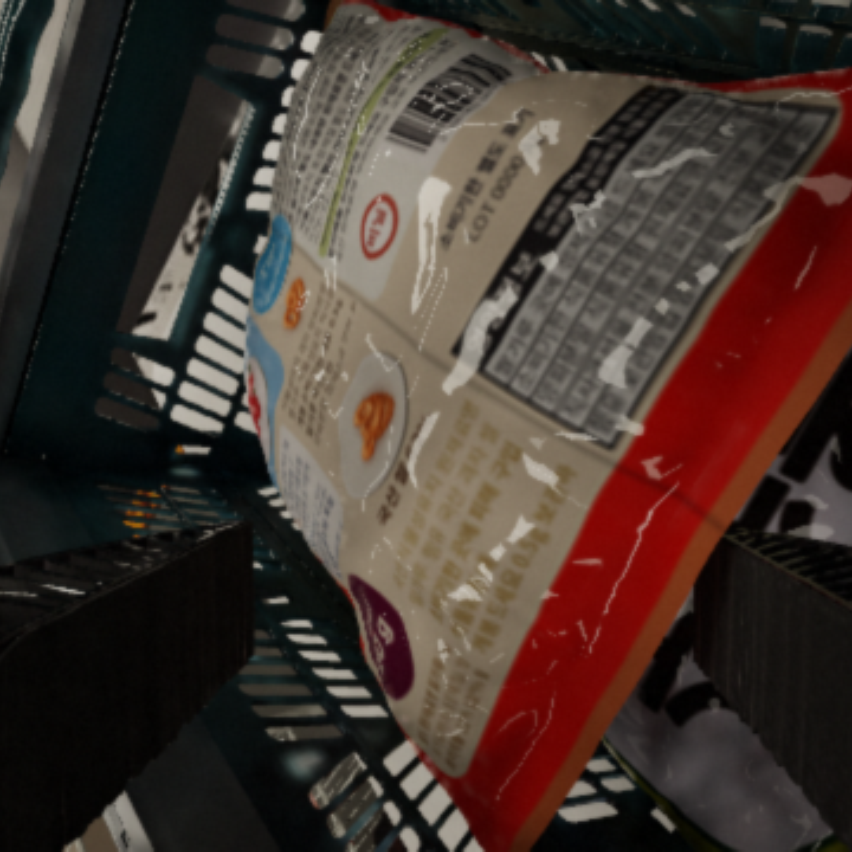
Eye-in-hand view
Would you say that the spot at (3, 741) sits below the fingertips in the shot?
Yes.
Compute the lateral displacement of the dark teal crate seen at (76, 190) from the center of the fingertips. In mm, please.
From here, 119 mm left.
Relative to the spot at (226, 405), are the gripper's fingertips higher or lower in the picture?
In the picture, the gripper's fingertips appear lower than the spot at (226, 405).
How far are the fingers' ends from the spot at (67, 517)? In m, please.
Roughly 0.137 m.
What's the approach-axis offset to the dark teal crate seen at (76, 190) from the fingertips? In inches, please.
Estimated 2.5 in.
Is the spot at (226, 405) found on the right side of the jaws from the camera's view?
no
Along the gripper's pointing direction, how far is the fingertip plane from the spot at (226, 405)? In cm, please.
It's 25.9 cm.
